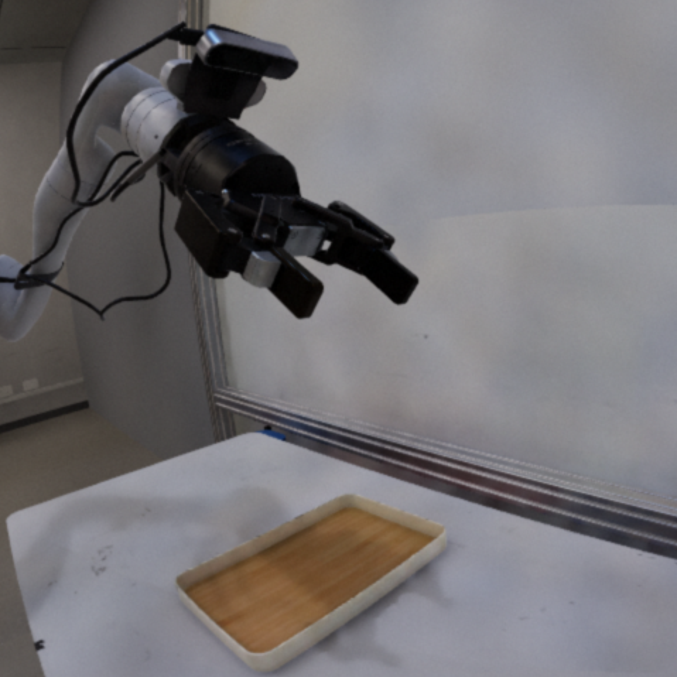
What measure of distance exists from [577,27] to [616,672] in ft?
2.84

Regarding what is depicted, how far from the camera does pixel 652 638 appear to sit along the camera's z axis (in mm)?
317

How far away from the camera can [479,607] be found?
0.42m

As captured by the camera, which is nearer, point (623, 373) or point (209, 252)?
point (209, 252)

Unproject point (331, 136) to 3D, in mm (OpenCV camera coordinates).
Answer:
(-22, -476, 1065)

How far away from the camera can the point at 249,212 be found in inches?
11.15

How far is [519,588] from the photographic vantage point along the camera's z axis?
0.44 meters

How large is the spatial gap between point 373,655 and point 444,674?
0.07 meters

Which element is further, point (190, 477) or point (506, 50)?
point (190, 477)

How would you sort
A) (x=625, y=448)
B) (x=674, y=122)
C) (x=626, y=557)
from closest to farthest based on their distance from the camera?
(x=626, y=557), (x=674, y=122), (x=625, y=448)

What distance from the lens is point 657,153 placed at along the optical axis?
0.55 meters

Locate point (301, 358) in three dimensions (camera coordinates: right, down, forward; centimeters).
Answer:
(-9.9, 5.3, 129.0)

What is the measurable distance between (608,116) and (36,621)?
3.422 ft

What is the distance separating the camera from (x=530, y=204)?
73.2 cm

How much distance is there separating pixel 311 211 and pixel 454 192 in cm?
60.7

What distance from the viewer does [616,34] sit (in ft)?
1.81

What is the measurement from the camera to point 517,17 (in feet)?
2.19
